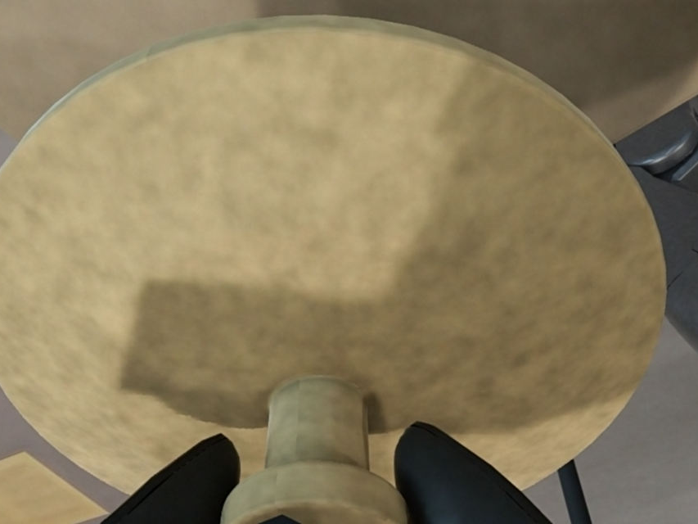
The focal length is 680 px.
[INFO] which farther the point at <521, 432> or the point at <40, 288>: point at <521, 432>
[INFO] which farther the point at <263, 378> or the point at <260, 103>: point at <263, 378>
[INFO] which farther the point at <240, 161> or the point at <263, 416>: point at <263, 416>
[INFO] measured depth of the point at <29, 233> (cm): 11.3
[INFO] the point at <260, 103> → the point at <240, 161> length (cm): 0.9
